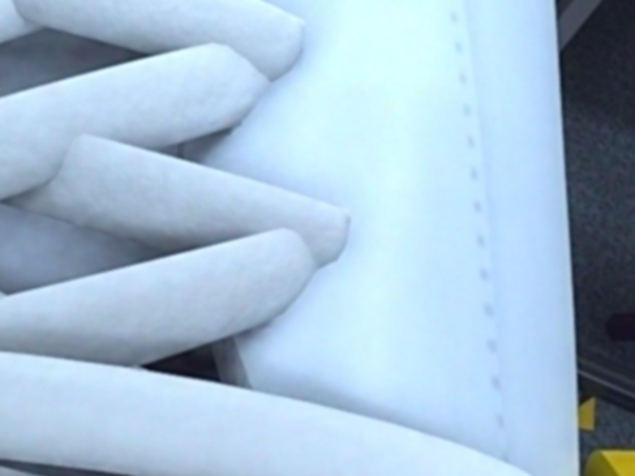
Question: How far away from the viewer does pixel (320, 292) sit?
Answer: approximately 3 inches

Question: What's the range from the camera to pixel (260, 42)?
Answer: approximately 3 inches

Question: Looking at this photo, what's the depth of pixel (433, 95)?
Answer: approximately 3 inches

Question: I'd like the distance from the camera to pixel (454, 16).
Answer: approximately 3 inches

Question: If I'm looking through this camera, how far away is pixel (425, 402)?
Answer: approximately 3 inches

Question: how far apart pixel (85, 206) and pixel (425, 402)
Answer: approximately 1 inch

